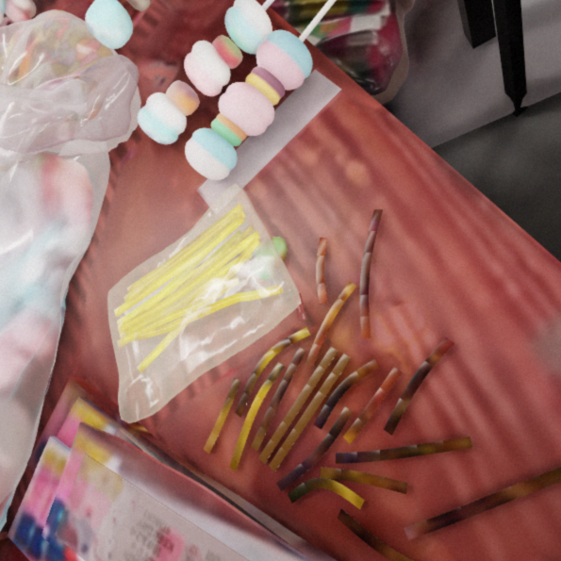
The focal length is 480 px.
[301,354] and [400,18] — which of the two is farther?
[400,18]

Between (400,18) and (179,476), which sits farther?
(400,18)

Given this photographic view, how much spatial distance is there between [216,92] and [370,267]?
14.8cm

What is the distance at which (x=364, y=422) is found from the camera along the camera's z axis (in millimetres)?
198

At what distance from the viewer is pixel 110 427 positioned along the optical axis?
0.807 ft

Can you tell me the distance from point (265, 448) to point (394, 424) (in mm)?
60

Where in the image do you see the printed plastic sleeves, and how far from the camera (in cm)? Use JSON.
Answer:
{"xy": [134, 552], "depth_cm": 20.8}

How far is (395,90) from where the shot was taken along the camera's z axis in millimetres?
929

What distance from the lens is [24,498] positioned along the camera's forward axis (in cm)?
25.6

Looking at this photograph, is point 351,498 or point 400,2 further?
point 400,2

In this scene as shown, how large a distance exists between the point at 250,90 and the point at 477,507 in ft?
0.693

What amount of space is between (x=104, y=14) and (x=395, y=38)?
70.8cm

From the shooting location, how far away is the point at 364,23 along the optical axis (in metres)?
0.841

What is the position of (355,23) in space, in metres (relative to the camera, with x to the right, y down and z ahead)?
(0.138, -0.470, 0.849)

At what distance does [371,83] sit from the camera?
2.913ft

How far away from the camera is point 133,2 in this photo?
28.0cm

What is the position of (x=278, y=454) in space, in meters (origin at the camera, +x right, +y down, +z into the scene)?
(-0.001, 0.077, 0.212)

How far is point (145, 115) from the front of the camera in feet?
0.907
